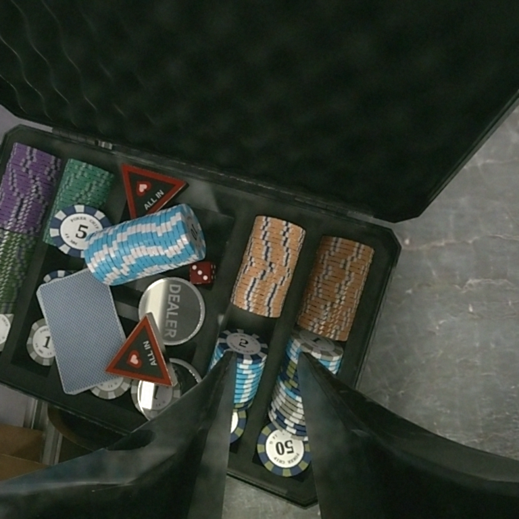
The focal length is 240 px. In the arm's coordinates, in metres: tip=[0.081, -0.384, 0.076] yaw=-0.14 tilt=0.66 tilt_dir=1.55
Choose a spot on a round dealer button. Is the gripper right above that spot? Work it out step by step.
Round dealer button: pixel (174, 294)
Where the gripper would land: (273, 316)
Gap right in the picture ~ -0.074 m
Gap up in the picture ~ 0.020 m
Picture right, in the arm's axes = (cos(yaw), sin(yaw)) = (cos(-0.14), sin(-0.14)) = (0.990, -0.140)
Picture up, in the arm's axes = (-sin(yaw), cos(yaw)) = (0.140, 0.990)
Move = gap right * picture right + gap up * picture up = -0.074 * (0.990, -0.140) + 0.020 * (0.140, 0.990) = (-0.070, 0.030) m
New position = tip + move = (0.081, -0.384) + (-0.070, 0.030) = (0.011, -0.354) m
Distance to move = sqrt((-0.070)**2 + 0.030**2) = 0.076 m
Lined up (within 0.02 m)? 0.076 >= 0.02, so no
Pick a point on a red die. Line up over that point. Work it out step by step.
Red die: pixel (209, 269)
Where the gripper would land: (273, 316)
Gap right in the picture ~ -0.047 m
Gap up in the picture ~ 0.038 m
Picture right, in the arm's axes = (cos(yaw), sin(yaw)) = (cos(-0.14), sin(-0.14)) = (0.990, -0.140)
Picture up, in the arm's axes = (-sin(yaw), cos(yaw)) = (0.140, 0.990)
Move = gap right * picture right + gap up * picture up = -0.047 * (0.990, -0.140) + 0.038 * (0.140, 0.990) = (-0.041, 0.044) m
New position = tip + move = (0.081, -0.384) + (-0.041, 0.044) = (0.040, -0.340) m
Distance to move = sqrt((-0.041)**2 + 0.044**2) = 0.060 m
Already lined up (within 0.02 m)? 0.060 >= 0.02, so no
